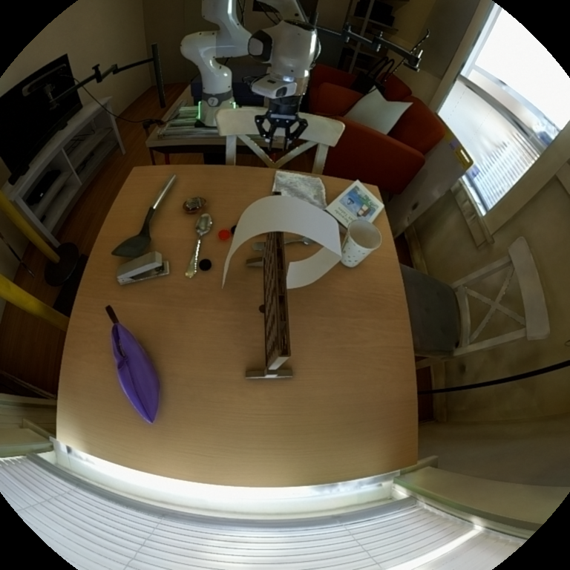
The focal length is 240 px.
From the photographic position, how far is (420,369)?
1289 millimetres

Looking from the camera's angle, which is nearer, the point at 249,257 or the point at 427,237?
the point at 249,257

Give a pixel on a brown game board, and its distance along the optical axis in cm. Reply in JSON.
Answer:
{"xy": [275, 255], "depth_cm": 32.3}

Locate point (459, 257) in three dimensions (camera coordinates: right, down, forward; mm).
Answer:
(1019, -162, 1155)

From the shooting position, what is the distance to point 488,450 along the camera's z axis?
0.433m

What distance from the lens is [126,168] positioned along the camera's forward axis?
1.664 meters

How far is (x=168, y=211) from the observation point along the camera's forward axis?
624 millimetres

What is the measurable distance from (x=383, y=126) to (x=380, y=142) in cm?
30.9

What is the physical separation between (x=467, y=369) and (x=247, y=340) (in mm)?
1230

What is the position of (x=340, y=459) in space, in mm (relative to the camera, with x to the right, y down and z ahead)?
(120, 379, 423)

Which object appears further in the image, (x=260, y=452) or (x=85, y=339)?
(x=85, y=339)

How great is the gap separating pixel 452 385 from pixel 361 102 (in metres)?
2.047

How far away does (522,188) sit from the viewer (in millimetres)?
658

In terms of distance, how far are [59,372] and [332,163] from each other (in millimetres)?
2160

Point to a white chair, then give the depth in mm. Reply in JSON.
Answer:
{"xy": [441, 307], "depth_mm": 918}

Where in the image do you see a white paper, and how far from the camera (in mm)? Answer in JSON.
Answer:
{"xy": [296, 214], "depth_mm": 360}

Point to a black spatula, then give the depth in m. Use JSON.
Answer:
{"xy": [133, 243], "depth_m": 0.537}

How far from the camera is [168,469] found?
36.3cm

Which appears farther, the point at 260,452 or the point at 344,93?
the point at 344,93

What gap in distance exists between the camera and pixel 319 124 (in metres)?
0.687

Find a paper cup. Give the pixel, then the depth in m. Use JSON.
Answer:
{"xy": [353, 254], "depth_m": 0.568}

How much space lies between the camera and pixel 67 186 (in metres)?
1.313
